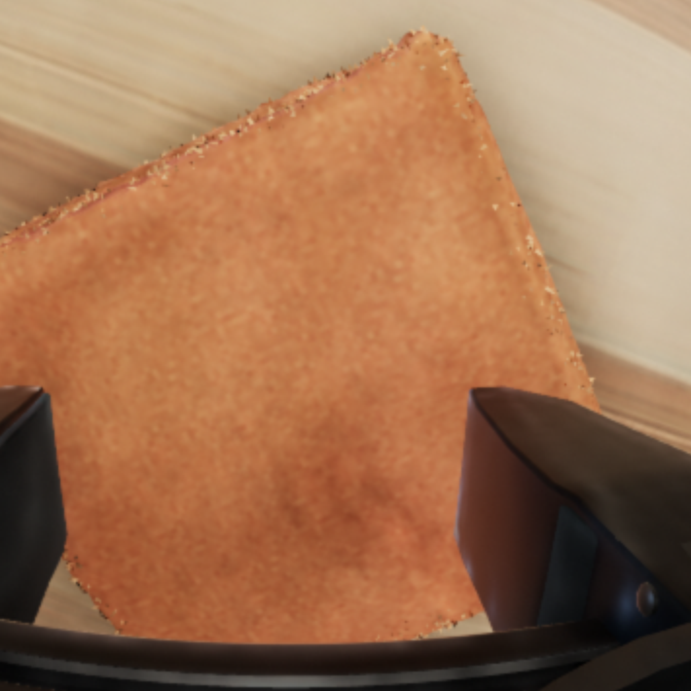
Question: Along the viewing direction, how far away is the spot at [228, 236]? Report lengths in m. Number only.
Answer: 0.102

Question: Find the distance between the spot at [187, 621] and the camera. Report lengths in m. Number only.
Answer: 0.120

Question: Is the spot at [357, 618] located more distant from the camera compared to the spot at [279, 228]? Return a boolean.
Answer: true

